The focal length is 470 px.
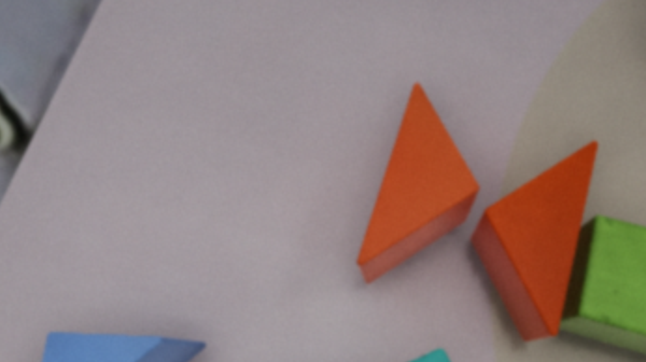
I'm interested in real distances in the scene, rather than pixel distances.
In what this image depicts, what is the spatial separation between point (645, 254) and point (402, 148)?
0.222 ft

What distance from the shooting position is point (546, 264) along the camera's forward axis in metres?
0.108

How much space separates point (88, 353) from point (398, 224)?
8.2 centimetres

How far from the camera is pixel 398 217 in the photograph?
4.69 inches

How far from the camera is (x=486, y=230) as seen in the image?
0.396ft

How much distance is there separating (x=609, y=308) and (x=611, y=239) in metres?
0.018

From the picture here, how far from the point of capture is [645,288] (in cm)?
10.1

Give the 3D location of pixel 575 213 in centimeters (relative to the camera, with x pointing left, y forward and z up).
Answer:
(-6.6, 11.2, -0.8)

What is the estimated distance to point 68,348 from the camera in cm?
12.0

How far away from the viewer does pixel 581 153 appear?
0.386 ft

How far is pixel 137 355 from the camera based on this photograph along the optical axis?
0.383ft

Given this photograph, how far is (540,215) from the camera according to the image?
113 mm

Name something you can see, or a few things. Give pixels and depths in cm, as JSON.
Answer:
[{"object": "orange triangular block", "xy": [529, 269], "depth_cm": 10.8}]

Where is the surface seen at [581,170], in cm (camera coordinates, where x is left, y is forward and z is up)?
(-6.9, 11.6, 0.3)
